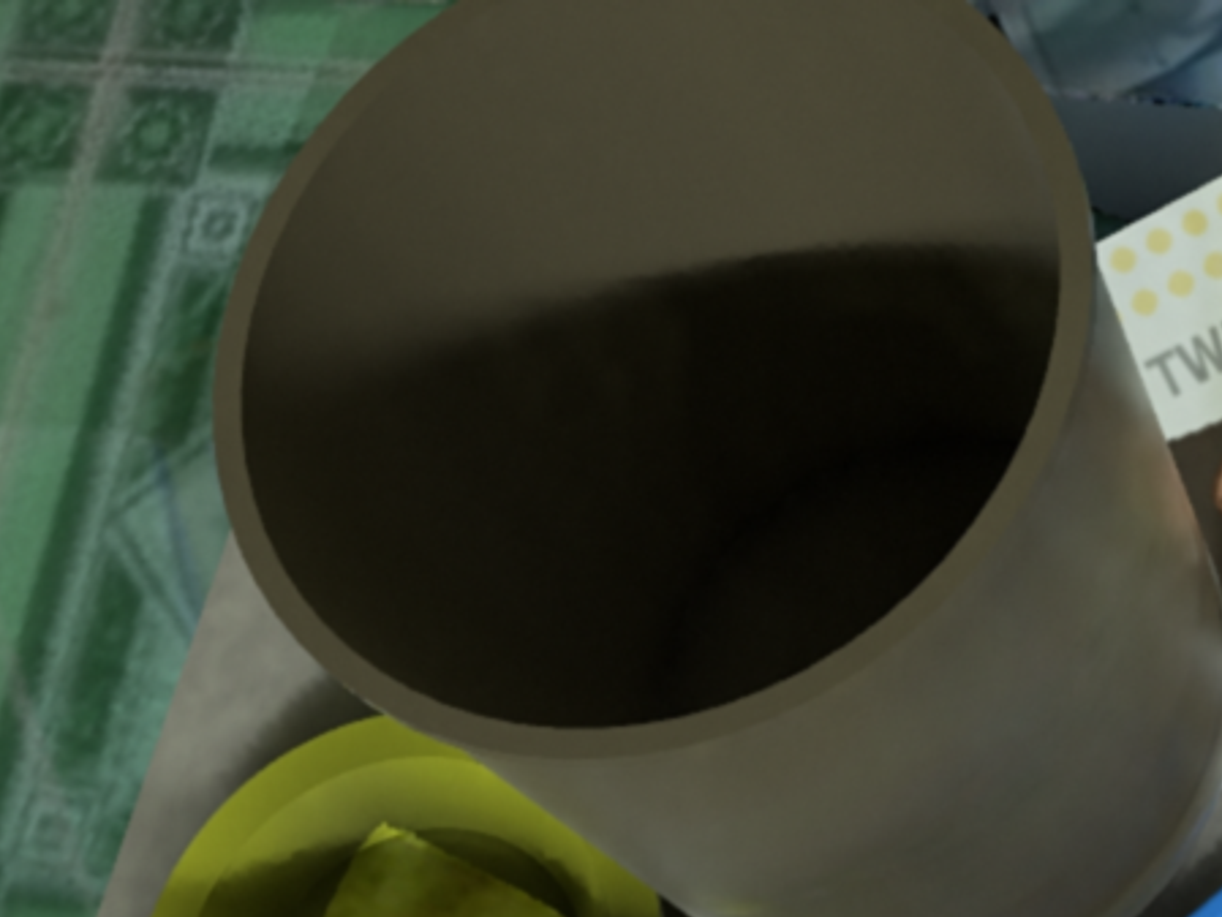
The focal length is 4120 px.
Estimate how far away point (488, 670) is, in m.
0.743
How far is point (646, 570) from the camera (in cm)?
81.0
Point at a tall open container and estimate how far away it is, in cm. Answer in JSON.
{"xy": [894, 591], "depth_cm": 81.8}
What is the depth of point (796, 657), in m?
0.818
